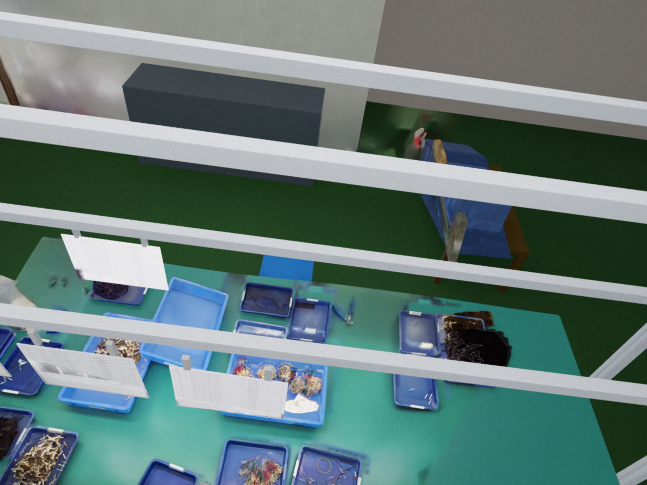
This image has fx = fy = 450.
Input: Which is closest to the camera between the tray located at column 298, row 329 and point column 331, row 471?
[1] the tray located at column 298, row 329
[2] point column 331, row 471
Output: 2
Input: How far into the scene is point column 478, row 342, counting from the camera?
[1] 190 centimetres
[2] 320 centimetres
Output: 1
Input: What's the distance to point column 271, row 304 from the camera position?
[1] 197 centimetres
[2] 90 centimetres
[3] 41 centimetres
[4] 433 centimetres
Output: 1
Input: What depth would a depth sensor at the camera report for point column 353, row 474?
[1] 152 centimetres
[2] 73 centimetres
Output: 1
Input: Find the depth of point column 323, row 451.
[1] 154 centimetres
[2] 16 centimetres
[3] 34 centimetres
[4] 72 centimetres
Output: 1
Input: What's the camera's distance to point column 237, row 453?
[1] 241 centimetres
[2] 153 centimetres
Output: 2
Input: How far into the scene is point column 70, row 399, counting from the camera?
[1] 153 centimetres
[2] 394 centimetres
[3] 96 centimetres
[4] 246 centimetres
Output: 1
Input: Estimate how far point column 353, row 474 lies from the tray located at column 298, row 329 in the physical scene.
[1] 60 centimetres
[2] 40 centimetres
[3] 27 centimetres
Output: 1
